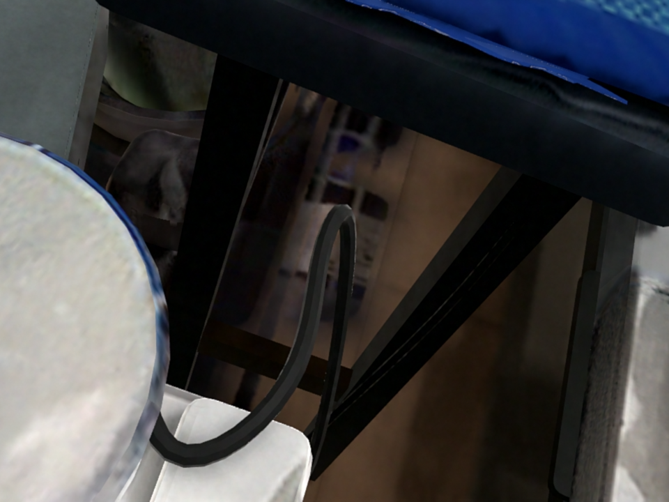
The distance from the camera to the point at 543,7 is 37.8 cm.
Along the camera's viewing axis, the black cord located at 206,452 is 24.4 cm out.
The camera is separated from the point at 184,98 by 109.6 cm.
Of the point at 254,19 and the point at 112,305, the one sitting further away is the point at 254,19.
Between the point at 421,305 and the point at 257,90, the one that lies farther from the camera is the point at 421,305.
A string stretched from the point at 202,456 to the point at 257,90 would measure 27.7 cm.
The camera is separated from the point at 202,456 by 24.3 cm.
